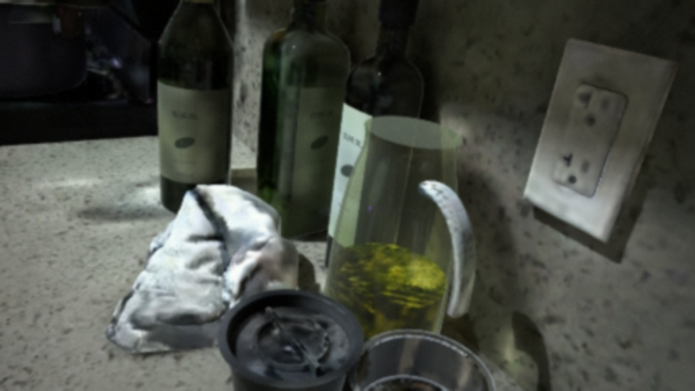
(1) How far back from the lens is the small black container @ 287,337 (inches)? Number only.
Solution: 14.4
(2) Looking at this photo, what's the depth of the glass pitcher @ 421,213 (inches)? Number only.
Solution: 15.1
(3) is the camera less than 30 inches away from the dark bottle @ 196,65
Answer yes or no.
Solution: Yes.
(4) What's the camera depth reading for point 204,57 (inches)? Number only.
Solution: 21.1
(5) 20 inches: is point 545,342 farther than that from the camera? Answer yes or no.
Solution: No.
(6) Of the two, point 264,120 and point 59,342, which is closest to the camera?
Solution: point 59,342
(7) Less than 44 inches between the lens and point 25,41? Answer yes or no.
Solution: Yes.
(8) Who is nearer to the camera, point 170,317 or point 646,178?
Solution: point 646,178
